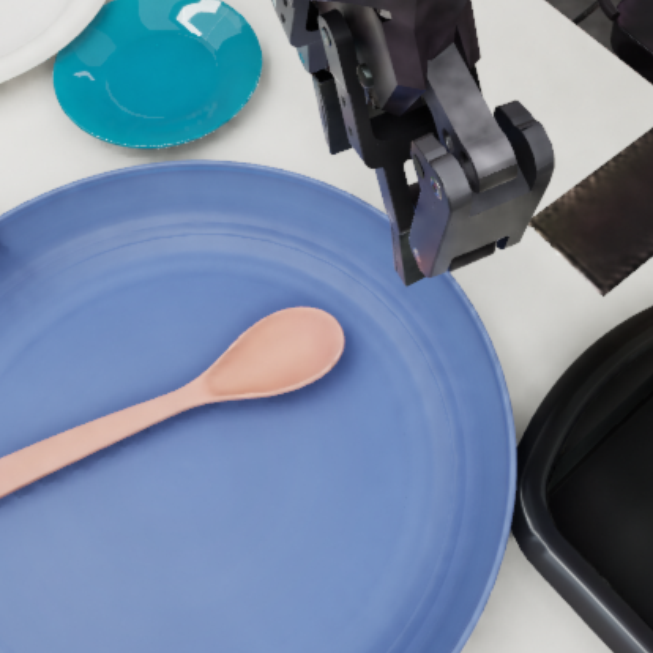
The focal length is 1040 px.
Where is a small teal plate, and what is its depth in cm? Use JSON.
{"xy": [138, 100], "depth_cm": 49.7}
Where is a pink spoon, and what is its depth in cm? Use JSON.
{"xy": [284, 347], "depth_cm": 41.9}
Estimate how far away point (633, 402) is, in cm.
42.2
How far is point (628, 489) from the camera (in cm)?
40.8
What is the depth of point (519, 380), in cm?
43.3
